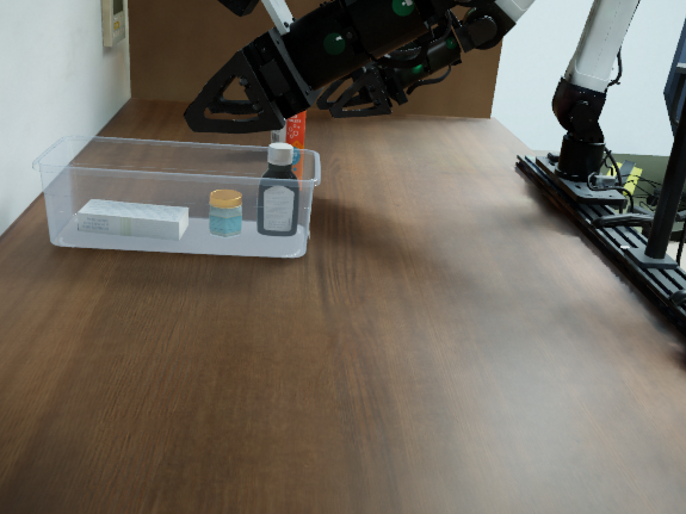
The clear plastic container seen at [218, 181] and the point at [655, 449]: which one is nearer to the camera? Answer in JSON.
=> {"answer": "point at [655, 449]"}
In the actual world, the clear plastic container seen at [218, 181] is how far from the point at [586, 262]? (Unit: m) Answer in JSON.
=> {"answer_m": 0.466}
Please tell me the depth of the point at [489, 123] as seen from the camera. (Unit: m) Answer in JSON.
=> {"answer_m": 1.603}
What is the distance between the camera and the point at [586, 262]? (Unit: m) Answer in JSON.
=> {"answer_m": 0.925}
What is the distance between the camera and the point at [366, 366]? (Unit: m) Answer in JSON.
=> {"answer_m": 0.669}
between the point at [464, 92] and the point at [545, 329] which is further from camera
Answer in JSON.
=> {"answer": "point at [464, 92]"}
